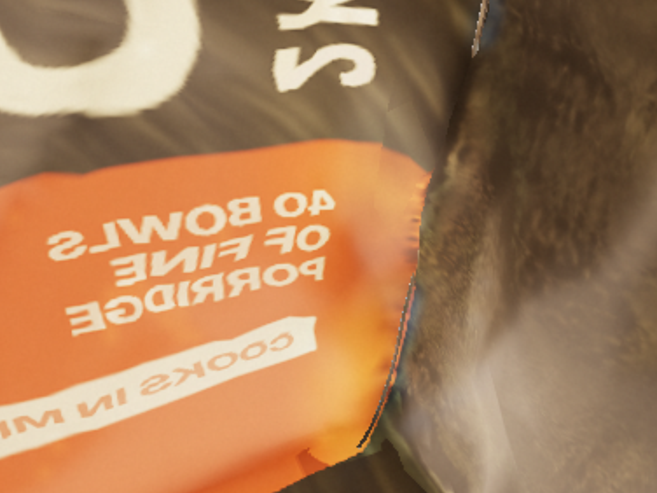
Which of the spot at (453, 432) and the spot at (252, 2) is at the greater distance from the camera? Reply in plain English.
Answer: It would be the spot at (453, 432).
Can you tell how far the spot at (287, 198) is from the camera? Answer in mm. Reply in plain English.
Answer: It's roughly 116 millimetres from the lens.
Estimate the distance that separates the spot at (201, 83) and the spot at (264, 350). Answer in mm. Reply in plain English.
Answer: About 74 millimetres apart.
I need to know if the spot at (264, 350) is closer than 200 millimetres to the camera. (yes/no)
Answer: yes
